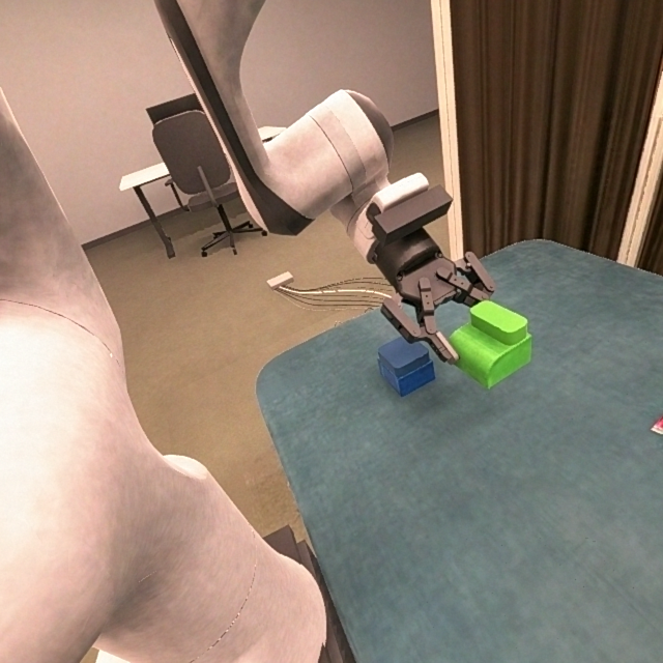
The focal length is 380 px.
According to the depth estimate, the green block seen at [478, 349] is 16 inches from the camera.
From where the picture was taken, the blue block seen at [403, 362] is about 22 inches away.
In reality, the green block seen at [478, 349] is 3 inches wide.
